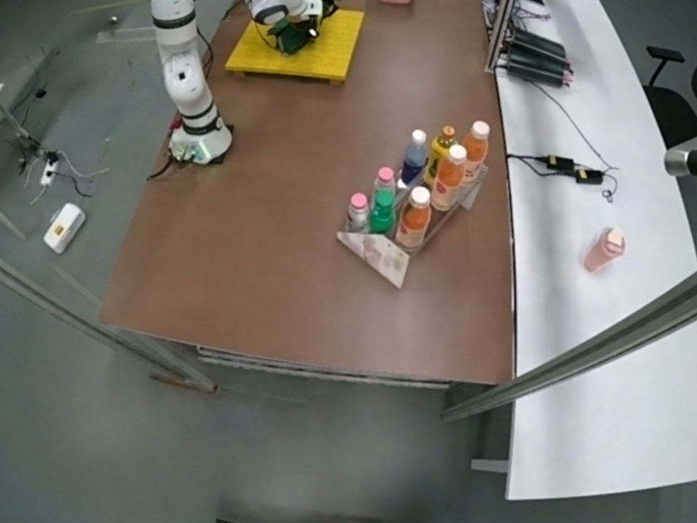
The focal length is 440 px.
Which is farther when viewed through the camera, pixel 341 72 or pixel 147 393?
pixel 147 393

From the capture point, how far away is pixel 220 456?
1.648m

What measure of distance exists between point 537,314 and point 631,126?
3.186ft

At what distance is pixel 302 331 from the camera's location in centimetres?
114.2

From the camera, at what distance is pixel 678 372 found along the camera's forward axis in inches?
42.01

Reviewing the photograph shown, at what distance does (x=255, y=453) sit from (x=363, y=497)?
47.4 centimetres

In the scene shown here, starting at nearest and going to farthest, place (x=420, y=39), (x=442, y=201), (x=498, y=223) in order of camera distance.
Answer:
1. (x=442, y=201)
2. (x=498, y=223)
3. (x=420, y=39)

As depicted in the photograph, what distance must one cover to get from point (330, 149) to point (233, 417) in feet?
3.795

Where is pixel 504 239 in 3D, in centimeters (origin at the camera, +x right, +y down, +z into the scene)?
(46.8, -6.2, 125.3)

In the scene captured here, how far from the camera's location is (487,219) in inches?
50.43

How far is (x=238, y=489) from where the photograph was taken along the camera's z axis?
159.2 cm

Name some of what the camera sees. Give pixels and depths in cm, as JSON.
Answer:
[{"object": "power supply", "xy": [526, 63], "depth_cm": 152.1}, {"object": "orange drink bottle", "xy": [441, 187], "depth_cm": 100.2}, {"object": "white box", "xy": [60, 227], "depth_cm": 200.2}, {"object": "pink cylinder", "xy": [595, 261], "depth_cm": 114.9}]

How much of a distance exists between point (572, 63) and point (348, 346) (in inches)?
60.57

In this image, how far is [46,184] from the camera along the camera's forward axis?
2211 millimetres

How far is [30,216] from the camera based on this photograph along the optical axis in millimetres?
2136

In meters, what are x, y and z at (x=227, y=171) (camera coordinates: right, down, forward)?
(-0.390, -0.291, 1.359)

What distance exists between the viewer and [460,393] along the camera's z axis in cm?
176.2

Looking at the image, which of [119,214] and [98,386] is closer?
[98,386]
